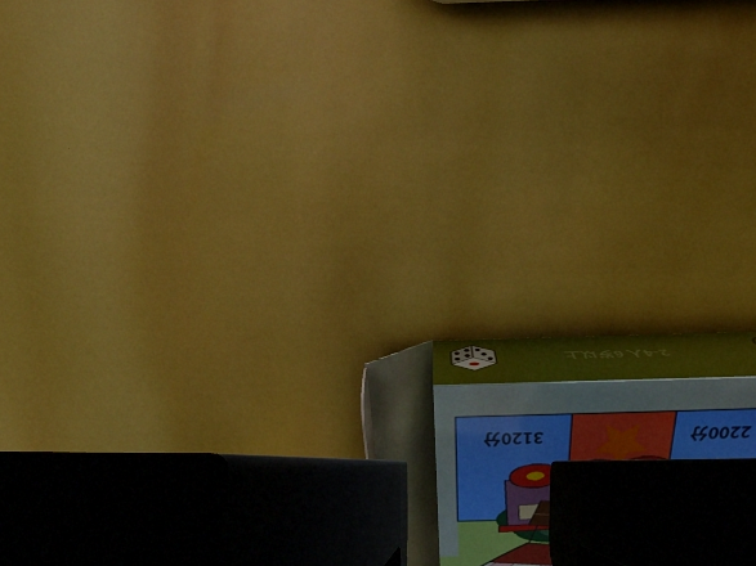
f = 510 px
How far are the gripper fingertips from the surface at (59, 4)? Something like 127 millimetres.
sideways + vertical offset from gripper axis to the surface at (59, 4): It's 83 millimetres to the left and 90 millimetres up.
